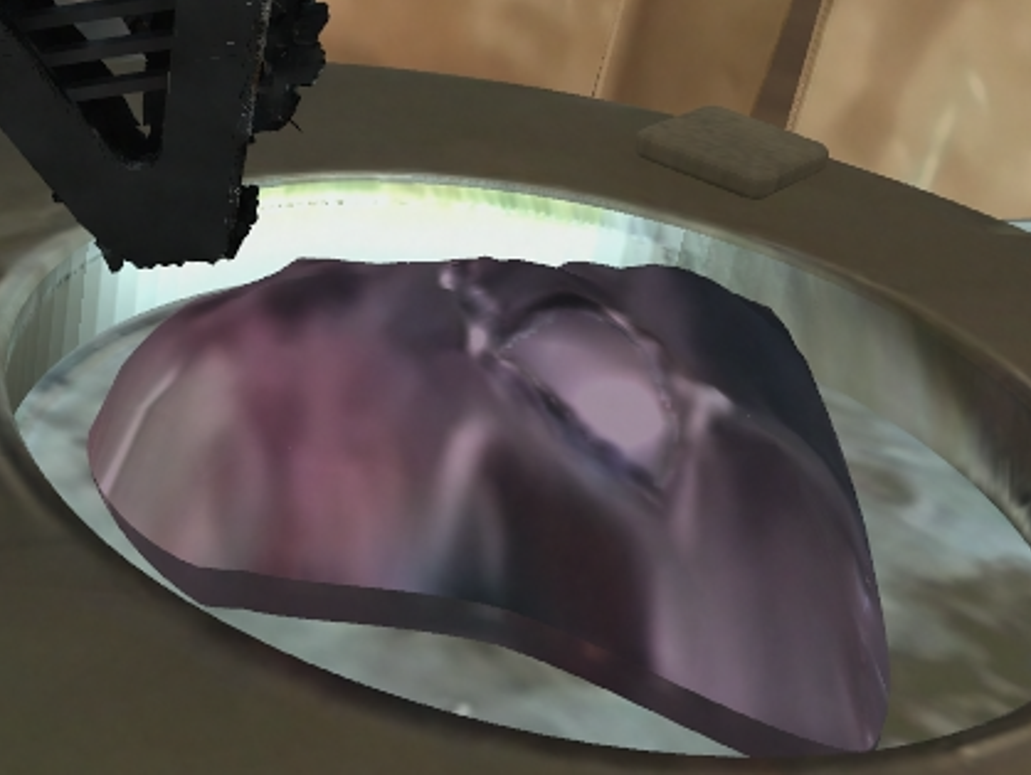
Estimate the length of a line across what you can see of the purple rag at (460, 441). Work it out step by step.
Actual size ≈ 12.5 cm
Endpoints: (133, 351), (870, 554)
Size in pixels = sqrt((870 - 133)^2 + (554 - 351)^2) = 764 px
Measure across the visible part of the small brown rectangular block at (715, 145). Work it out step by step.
Actual size ≈ 3.6 cm
Endpoints: (654, 123), (803, 177)
Size in pixels = sqrt((803 - 654)^2 + (177 - 123)^2) = 158 px
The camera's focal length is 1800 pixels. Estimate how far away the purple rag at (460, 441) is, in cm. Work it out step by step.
Depth = focal length * actual size / size in pixels = 1800 * 12.5 / 764 = 29.5 cm
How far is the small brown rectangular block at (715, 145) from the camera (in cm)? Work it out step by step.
Depth = focal length * actual size / size in pixels = 1800 * 3.6 / 158 = 41.0 cm
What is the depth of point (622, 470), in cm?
28.5
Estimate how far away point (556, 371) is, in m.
0.304
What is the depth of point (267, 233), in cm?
36.1
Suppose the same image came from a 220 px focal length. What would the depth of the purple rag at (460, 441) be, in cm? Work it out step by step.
Depth = focal length * actual size / size in pixels = 220 * 12.5 / 764 = 3.6 cm
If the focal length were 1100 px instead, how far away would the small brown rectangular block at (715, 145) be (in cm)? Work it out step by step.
Depth = focal length * actual size / size in pixels = 1100 * 3.6 / 158 = 25.1 cm
